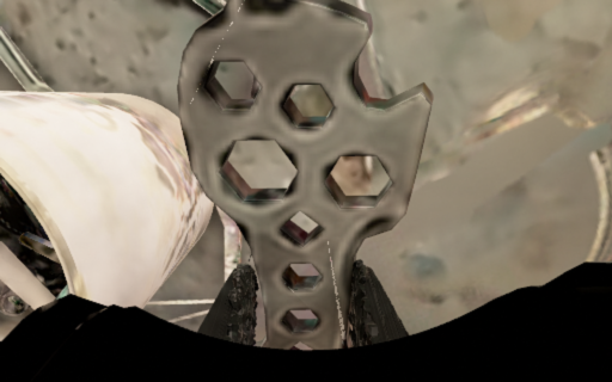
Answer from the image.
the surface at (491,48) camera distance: 24 cm
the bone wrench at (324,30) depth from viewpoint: 8 cm
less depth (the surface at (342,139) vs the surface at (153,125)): The surface at (342,139)
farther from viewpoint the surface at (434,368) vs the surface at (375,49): The surface at (375,49)
